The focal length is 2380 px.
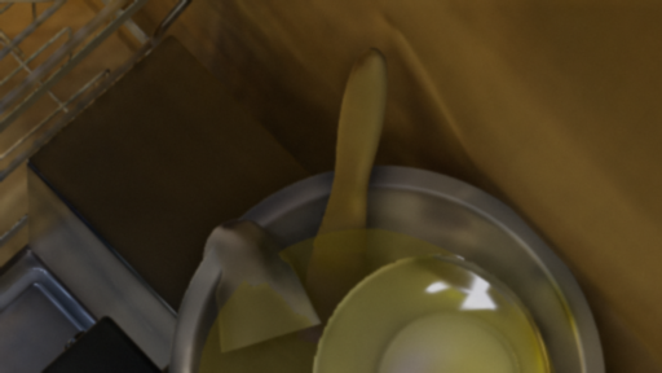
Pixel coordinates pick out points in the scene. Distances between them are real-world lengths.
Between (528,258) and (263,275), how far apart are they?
0.373 ft

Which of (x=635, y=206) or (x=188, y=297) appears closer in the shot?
(x=635, y=206)

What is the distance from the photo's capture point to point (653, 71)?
0.795m

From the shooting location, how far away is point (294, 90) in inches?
44.68

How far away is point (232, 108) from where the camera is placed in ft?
3.482

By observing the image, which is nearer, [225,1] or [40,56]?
[225,1]

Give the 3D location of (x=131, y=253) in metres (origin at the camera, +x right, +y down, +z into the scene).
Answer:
(-0.087, 0.029, 1.040)

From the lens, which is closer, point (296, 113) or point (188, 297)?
point (188, 297)

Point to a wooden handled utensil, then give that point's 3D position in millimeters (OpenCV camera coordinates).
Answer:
[356, 172], at (10, -6, 987)

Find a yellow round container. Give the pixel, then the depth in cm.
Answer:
[473, 267], 99.7 cm

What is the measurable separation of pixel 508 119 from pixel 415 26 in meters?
0.052

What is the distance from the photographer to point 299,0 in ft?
3.390

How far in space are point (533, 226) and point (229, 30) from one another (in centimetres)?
21.8

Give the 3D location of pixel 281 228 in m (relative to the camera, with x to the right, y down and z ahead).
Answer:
(-0.021, 0.018, 1.004)

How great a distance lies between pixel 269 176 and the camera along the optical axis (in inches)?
41.54

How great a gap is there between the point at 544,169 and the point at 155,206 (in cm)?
19.3

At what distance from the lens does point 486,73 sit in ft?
3.010

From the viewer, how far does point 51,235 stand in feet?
3.687

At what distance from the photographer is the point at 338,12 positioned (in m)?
1.004
